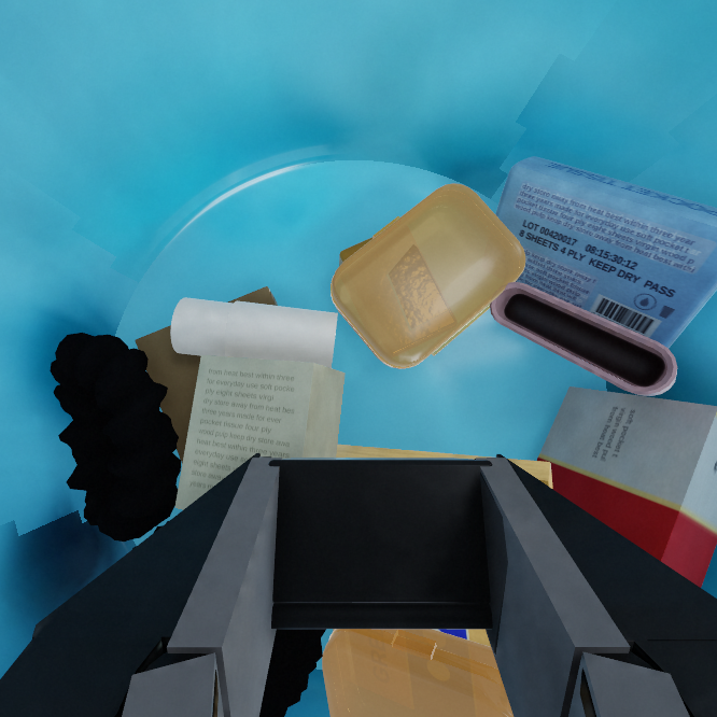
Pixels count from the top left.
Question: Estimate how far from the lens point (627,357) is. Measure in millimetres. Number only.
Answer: 111

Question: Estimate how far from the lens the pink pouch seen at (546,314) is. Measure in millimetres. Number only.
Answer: 126

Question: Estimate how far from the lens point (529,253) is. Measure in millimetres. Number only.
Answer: 148

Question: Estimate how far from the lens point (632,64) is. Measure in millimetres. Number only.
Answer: 113

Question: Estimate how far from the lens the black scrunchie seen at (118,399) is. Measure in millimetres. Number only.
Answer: 125

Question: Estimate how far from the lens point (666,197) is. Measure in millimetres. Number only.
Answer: 119

